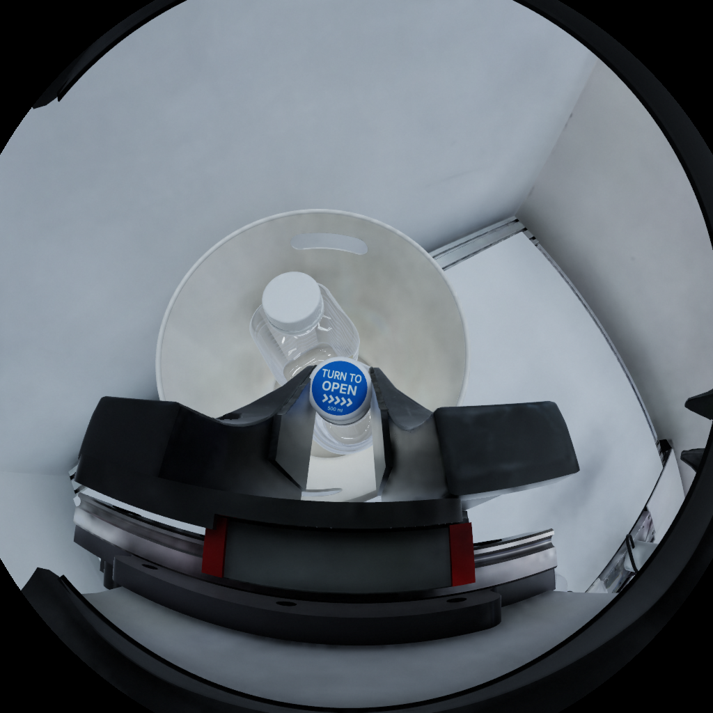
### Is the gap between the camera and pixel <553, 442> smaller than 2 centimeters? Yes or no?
No.

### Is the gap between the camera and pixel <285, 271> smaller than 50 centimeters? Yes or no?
Yes.

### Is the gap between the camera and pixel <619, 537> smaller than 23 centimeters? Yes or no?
No.

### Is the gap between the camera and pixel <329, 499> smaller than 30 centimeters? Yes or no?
Yes.

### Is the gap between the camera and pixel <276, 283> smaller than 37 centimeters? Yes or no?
Yes.

